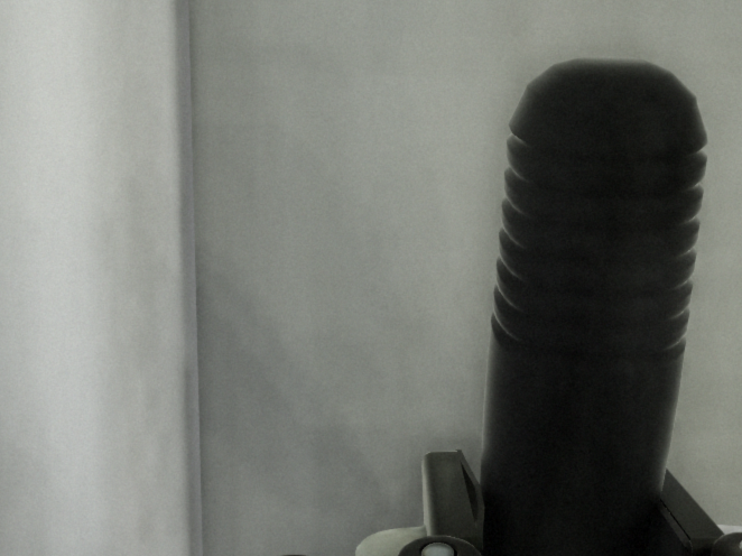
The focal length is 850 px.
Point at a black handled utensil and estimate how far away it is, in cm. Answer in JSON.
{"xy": [609, 373], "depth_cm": 12.5}
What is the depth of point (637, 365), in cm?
12.4
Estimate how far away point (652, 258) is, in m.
0.118
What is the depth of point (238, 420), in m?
0.181
